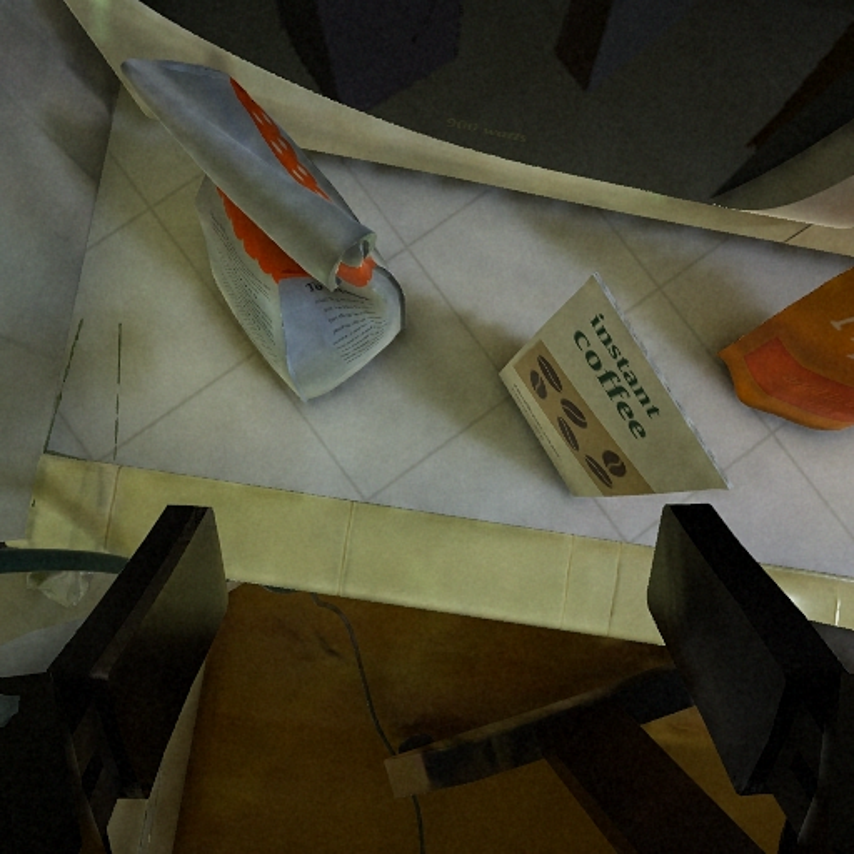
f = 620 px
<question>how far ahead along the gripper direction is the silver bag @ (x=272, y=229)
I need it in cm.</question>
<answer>roughly 11.8 cm</answer>
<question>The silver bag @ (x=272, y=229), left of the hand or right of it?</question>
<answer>left</answer>
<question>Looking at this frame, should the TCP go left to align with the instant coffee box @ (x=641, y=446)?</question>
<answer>no</answer>
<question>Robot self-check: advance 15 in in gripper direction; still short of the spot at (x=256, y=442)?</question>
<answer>no</answer>
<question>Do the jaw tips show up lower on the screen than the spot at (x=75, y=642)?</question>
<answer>no</answer>
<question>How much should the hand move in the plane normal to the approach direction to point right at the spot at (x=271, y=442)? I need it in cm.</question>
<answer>9.1 cm to the left, then 9.9 cm down</answer>
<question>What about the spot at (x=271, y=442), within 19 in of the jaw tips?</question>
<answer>yes</answer>
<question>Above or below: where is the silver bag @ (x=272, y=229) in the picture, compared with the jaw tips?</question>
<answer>above</answer>
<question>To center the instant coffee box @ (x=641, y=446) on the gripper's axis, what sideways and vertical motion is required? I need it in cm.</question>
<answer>8.1 cm to the right, then 4.6 cm down</answer>
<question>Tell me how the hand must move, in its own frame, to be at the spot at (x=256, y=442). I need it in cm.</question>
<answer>10.0 cm to the left, then 9.8 cm down, then 22.2 cm forward</answer>
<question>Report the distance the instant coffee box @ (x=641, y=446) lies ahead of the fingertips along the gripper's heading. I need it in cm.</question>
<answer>roughly 11.8 cm</answer>
